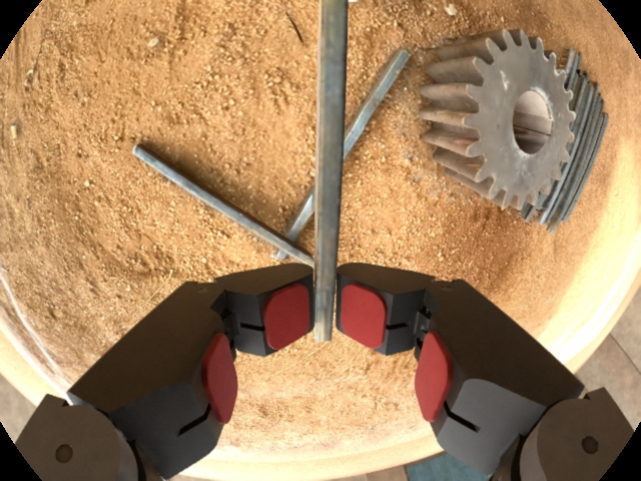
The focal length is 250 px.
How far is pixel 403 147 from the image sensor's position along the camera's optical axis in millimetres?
240

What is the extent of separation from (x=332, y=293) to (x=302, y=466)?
1.42 metres

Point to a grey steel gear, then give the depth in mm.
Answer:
(474, 95), 147 mm

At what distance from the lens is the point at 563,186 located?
24.9 cm

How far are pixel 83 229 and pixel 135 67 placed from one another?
8.55 inches

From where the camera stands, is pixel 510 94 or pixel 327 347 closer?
pixel 510 94

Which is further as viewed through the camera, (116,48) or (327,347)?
(327,347)

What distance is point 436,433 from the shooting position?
68 millimetres

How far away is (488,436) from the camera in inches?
1.96

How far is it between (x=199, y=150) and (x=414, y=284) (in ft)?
0.72

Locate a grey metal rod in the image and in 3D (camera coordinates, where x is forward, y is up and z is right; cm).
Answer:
(327,45), at (8.2, 7.9, 0.3)

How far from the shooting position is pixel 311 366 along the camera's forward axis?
401mm

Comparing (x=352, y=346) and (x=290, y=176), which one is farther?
(x=352, y=346)

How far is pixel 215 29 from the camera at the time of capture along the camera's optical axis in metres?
0.16

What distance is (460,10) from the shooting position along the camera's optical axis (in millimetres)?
162

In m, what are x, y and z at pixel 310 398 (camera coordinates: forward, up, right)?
(0.524, -0.376, -0.023)

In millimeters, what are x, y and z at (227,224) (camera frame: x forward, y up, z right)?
(261, 17, -100)

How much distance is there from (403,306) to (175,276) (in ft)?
0.92

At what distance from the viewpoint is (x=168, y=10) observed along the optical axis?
0.452ft
